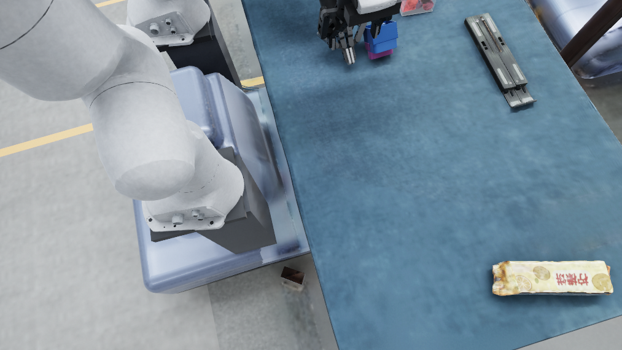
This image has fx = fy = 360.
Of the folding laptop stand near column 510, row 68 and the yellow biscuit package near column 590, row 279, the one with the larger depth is the folding laptop stand.
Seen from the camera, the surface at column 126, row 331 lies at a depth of 142.6cm.
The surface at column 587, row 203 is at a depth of 75.4cm.
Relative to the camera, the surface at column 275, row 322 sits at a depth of 141.4cm.
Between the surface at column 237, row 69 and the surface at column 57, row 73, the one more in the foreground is the surface at column 57, row 73.
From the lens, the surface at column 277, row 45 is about 93.0cm away.
